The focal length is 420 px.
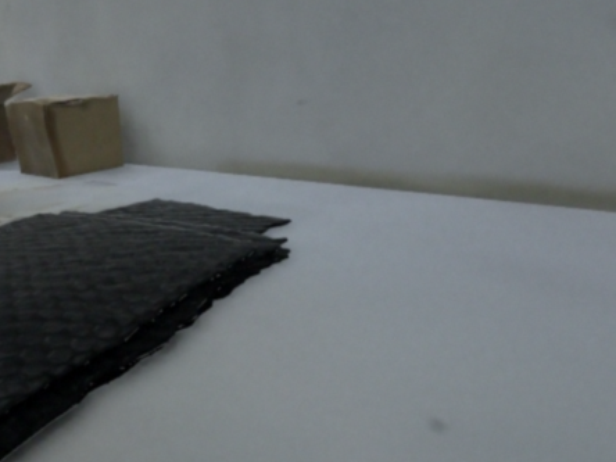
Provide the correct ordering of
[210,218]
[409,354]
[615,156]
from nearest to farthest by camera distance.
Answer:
[409,354]
[210,218]
[615,156]

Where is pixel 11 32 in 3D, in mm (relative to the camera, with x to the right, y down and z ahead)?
(-576, -385, 701)

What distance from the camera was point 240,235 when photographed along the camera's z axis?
0.294m

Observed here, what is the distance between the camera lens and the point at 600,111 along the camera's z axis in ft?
1.310

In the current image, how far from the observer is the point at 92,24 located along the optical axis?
603mm

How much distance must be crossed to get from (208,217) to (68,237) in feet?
0.409

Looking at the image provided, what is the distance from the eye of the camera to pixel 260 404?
0.148 m

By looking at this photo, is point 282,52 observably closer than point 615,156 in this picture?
No

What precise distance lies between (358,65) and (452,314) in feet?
1.021

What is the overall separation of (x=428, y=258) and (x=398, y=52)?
236 millimetres

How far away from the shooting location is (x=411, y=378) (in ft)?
0.571

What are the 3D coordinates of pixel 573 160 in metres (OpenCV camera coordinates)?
(0.193, -0.052, 0.413)

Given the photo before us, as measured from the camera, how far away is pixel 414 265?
282 mm

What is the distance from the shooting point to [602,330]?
0.731 feet

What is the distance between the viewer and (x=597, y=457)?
0.485 feet

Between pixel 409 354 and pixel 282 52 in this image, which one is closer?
pixel 409 354

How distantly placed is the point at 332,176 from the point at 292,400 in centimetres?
37.1
